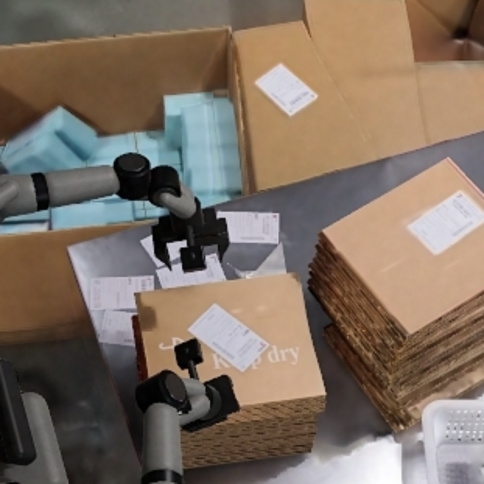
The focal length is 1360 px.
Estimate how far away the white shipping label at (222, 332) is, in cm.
250.3
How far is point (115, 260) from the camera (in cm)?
281.7
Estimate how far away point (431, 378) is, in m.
2.525
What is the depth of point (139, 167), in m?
2.273
